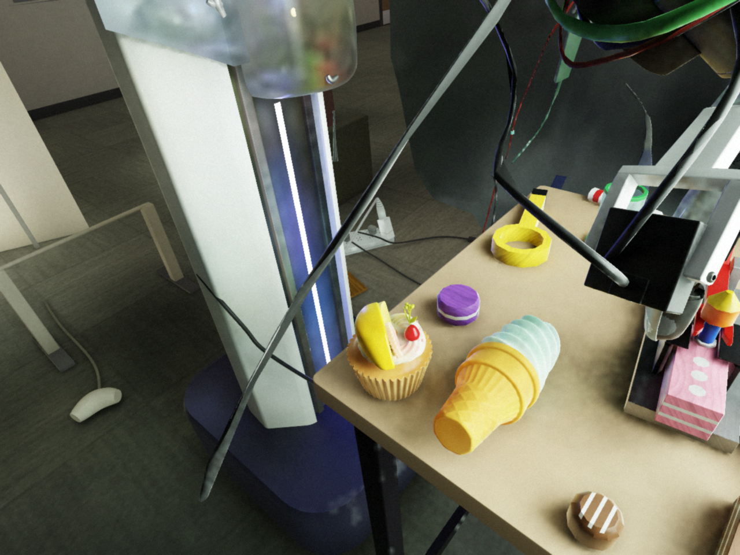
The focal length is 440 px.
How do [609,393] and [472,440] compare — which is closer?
[472,440]

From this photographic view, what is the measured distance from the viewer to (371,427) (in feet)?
1.090

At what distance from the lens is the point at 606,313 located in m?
0.403

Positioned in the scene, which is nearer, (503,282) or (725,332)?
(725,332)

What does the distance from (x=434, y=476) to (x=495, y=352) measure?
0.094 metres

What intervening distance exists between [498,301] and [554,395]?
4.49 inches

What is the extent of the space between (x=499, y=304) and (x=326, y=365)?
0.578 ft

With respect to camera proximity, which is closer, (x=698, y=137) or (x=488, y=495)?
(x=698, y=137)

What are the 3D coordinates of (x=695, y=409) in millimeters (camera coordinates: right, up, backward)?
(203, -82, -274)

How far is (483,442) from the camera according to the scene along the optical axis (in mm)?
310

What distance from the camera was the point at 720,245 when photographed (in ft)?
0.483

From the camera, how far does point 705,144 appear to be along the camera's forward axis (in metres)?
0.146

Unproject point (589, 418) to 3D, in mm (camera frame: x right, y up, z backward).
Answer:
(159, -102, -318)

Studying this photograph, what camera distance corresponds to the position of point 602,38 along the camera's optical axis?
0.194 m

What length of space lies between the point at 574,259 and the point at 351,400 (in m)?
0.289

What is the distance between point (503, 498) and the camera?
10.94 inches

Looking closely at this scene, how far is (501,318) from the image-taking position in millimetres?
408
